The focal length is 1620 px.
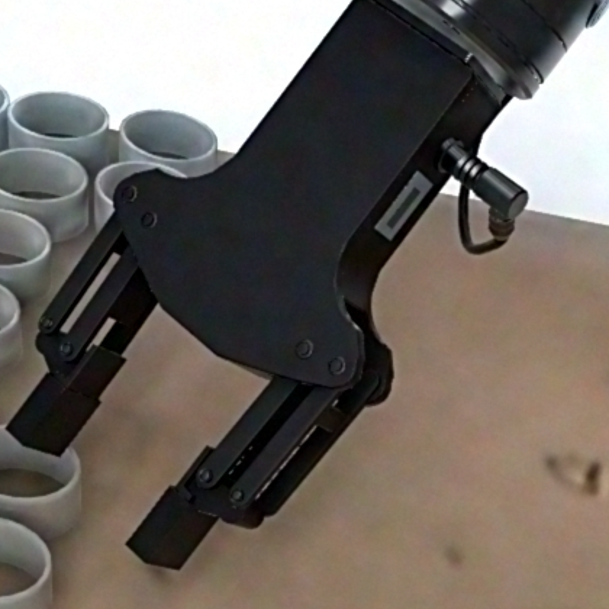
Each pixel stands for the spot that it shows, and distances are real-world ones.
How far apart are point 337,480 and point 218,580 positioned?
5.2 centimetres

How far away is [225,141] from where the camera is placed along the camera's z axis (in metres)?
0.661

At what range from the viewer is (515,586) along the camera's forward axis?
460 millimetres

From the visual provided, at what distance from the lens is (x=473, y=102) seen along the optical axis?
410 millimetres

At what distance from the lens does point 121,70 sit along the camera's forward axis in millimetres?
689

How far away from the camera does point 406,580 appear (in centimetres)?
45.8

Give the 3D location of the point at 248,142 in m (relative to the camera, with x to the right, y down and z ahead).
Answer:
(-0.014, -0.042, 0.426)

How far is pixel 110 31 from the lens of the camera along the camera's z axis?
2.324 ft

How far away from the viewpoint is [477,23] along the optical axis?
0.395m

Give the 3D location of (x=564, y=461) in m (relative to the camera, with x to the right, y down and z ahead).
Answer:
(0.081, 0.049, 0.497)

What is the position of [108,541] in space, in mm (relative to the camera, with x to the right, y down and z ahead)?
(-55, 67, 459)

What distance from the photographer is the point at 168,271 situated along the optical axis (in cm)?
42.6

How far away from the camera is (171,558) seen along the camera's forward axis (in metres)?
0.419
